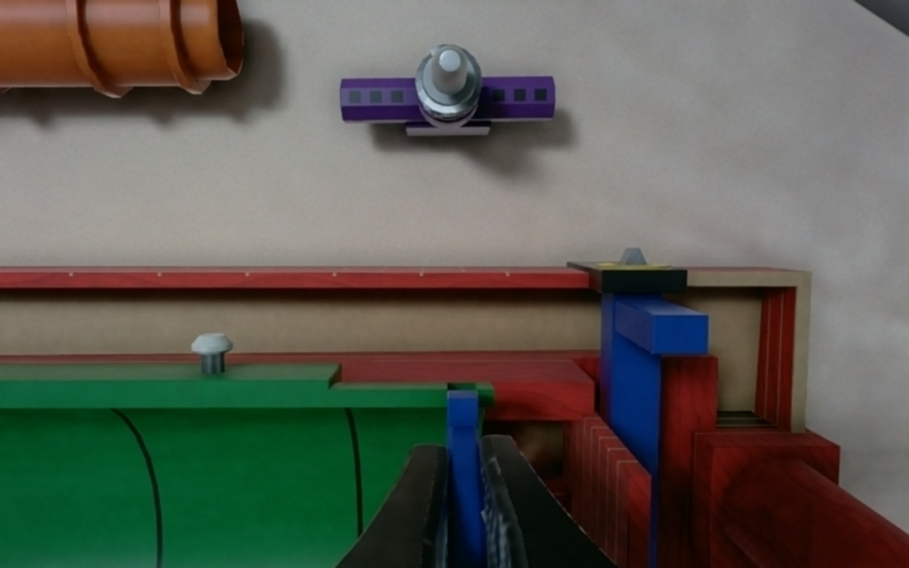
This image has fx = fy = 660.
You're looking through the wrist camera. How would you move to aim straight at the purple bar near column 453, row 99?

Left: 0.1 cm, then up: 6.2 cm

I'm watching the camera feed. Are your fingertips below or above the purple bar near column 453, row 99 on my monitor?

Below

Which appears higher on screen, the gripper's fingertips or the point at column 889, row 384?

The point at column 889, row 384

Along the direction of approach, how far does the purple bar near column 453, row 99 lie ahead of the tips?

9.8 cm

